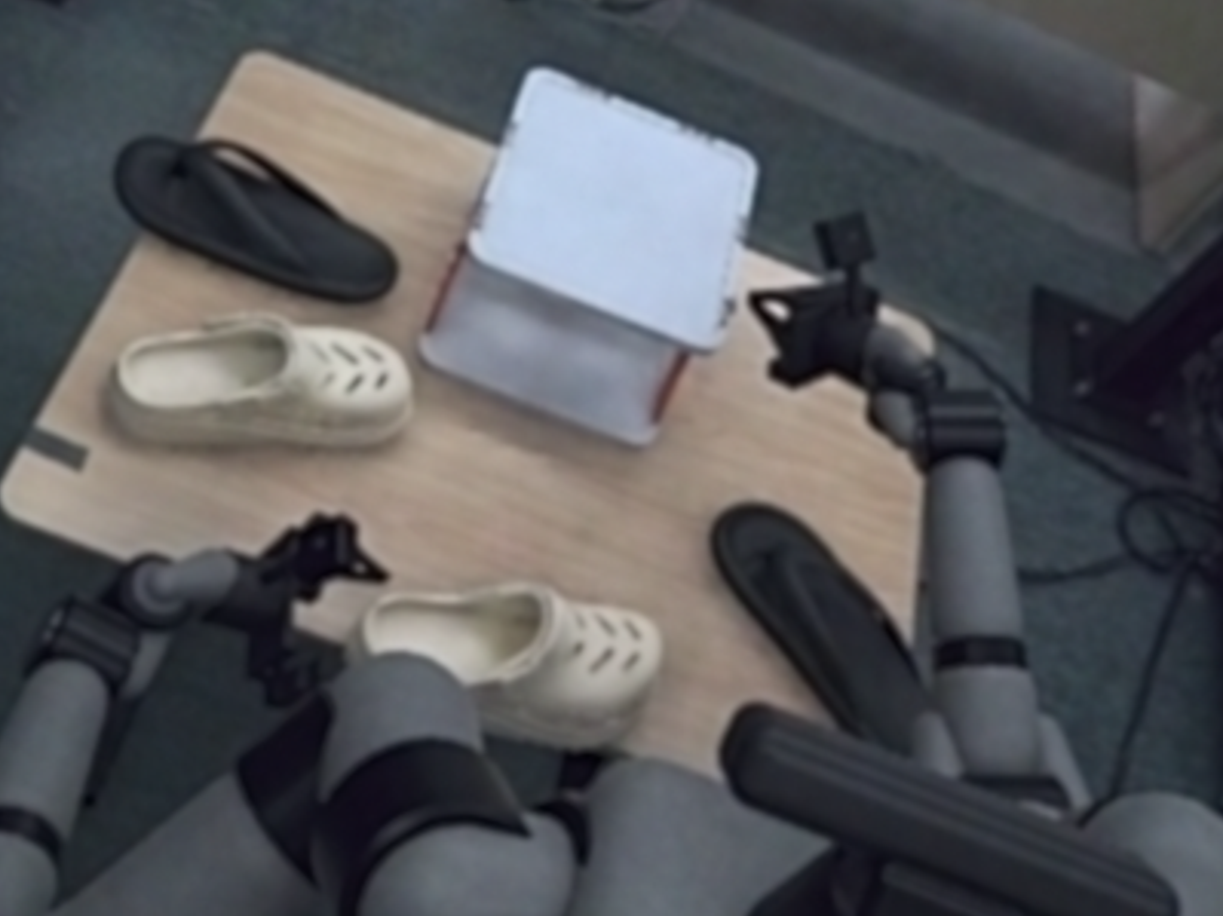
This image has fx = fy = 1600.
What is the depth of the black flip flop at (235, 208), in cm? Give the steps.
True size ≈ 28.7 cm
Edges: (116, 157), (398, 277)
Apparent size = √((398 − 116)² + (277 − 157)²) = 306 px
Distance = focal length × true size ÷ apparent size = 1600 × 28.7 ÷ 306 = 150.1 cm
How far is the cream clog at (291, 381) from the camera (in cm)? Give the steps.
True size ≈ 25.6 cm
Edges: (107, 378), (410, 383)
Apparent size = √((410 − 107)² + (383 − 378)²) = 303 px
Distance = focal length × true size ÷ apparent size = 1600 × 25.6 ÷ 303 = 135.2 cm
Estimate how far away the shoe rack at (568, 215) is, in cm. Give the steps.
True size ≈ 31.0 cm
Edges: (539, 416), (657, 117)
Apparent size = √((657 − 539)² + (416 − 117)²) = 321 px
Distance = focal length × true size ÷ apparent size = 1600 × 31.0 ÷ 321 = 154.5 cm
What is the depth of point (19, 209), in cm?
222.6
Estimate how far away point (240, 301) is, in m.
1.473
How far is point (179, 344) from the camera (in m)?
1.374
